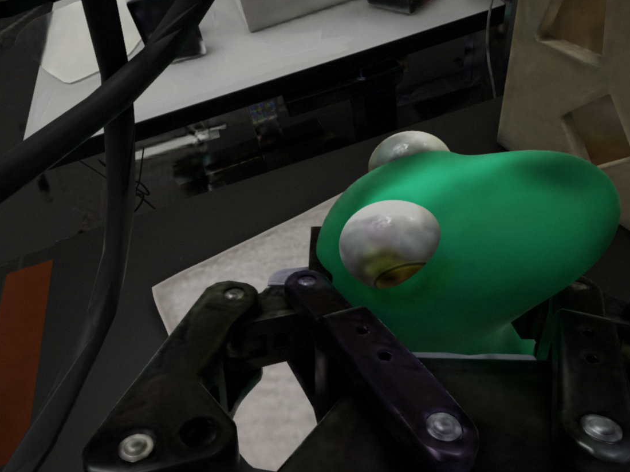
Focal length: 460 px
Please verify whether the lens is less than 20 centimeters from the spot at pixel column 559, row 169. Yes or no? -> yes
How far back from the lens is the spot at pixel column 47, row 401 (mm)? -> 71 millimeters
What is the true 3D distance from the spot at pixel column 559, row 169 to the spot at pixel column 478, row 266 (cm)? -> 3.4 centimeters
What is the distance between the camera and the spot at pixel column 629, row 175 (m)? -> 0.247 meters
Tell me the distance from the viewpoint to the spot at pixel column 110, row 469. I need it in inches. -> 2.7 inches
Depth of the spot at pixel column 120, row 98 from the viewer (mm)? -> 66 millimeters
